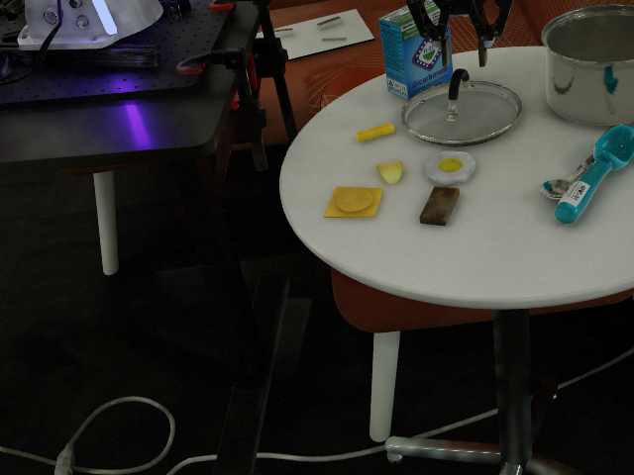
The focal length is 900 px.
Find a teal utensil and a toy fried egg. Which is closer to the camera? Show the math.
Teal utensil: pixel (571, 206), depth ≈ 102.8 cm
Toy fried egg: pixel (438, 172), depth ≈ 115.8 cm
Depths: 102.8 < 115.8
Closer to the camera: teal utensil
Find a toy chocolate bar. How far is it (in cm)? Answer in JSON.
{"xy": [436, 204], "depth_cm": 109.9}
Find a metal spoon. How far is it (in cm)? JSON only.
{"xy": [561, 185], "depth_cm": 110.0}
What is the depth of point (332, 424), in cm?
181.5
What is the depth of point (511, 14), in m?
2.140
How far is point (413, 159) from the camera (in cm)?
120.7
